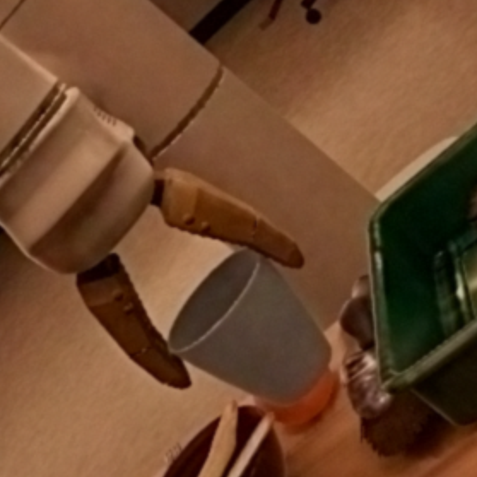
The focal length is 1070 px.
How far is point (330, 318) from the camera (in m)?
1.309
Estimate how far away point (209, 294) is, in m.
0.688
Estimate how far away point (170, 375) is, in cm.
64.3
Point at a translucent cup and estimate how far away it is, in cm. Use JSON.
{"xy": [264, 318], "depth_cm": 62.1}
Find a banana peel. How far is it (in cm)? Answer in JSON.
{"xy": [224, 450], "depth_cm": 89.2}
